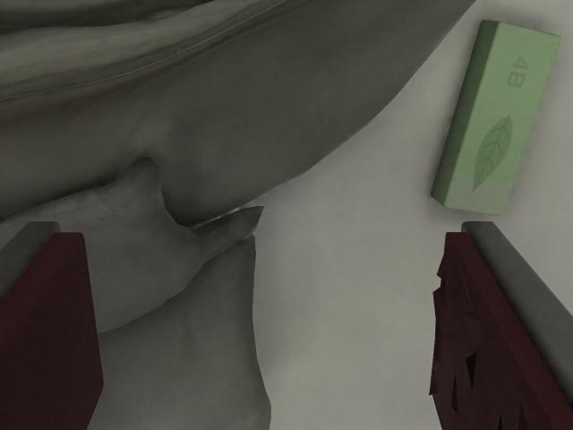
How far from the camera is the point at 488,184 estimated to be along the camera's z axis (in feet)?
0.64

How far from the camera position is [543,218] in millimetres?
218

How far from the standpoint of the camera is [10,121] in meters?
0.10

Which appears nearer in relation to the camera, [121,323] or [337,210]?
[121,323]

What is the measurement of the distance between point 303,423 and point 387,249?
0.224ft

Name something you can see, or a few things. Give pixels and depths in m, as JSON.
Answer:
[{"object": "green eraser", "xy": [522, 75], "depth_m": 0.187}]

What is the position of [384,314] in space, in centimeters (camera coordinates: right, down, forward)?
(3.3, 3.3, 21.8)

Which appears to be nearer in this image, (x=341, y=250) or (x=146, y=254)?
(x=146, y=254)

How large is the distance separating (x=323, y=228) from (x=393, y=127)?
37 millimetres

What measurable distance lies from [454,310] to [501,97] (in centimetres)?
13.5

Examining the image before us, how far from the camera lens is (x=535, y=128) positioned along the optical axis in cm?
20.6

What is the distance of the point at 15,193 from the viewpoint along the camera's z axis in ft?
0.35

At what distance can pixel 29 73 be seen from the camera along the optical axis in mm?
101

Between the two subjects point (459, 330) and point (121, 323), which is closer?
point (459, 330)

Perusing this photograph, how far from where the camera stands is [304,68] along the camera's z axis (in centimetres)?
12.8

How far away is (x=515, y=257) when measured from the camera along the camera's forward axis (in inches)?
2.55

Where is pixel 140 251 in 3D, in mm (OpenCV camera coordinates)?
(-28, 7, 126)
